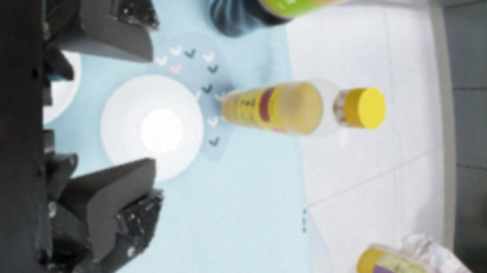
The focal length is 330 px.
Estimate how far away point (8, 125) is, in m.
0.06
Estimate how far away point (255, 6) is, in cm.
27.2
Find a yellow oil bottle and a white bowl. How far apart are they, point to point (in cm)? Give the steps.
Yellow oil bottle: at (307, 99), depth ≈ 23.2 cm
White bowl: at (130, 133), depth ≈ 28.0 cm
Offset across the image ≈ 15.6 cm
Depth offset = 28.0 − 23.2 = 4.8 cm
Total distance = √(offset across the image² + depth offset²) = √(15.6² + 4.8²) = 16.3 cm
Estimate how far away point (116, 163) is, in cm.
30.0
